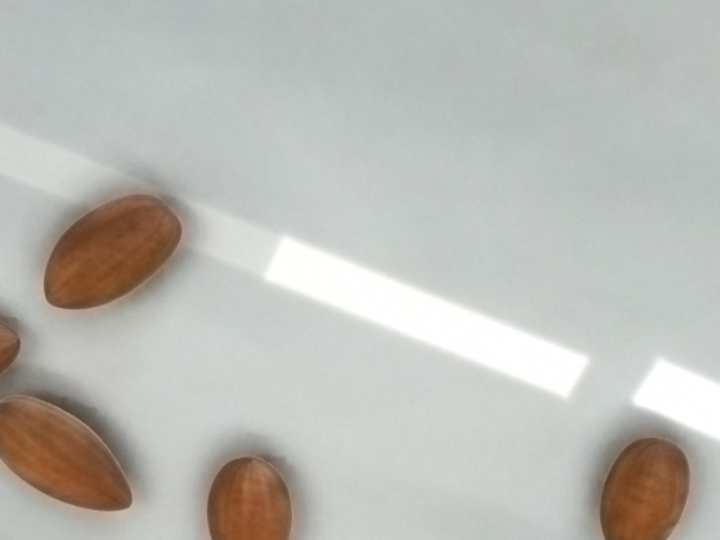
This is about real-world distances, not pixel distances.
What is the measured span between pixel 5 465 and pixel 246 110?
0.203ft

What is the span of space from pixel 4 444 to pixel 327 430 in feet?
0.14

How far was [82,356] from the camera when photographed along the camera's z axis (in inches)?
6.70

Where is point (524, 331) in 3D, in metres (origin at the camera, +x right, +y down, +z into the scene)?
(0.021, 0.008, 0.167)

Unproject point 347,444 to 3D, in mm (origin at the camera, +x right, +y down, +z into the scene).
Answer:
(-2, 23, 176)

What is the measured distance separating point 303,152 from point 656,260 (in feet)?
0.15

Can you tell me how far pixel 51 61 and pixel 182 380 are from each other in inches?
1.76

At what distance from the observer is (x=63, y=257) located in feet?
0.52

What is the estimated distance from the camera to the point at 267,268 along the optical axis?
16.4cm

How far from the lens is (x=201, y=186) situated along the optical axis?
159 millimetres

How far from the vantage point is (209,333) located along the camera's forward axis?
0.552ft

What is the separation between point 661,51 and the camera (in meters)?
0.15

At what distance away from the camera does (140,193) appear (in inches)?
6.10

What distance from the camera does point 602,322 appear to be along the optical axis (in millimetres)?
166

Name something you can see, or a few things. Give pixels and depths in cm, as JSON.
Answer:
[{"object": "brown almond", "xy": [261, 501], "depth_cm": 17.2}]
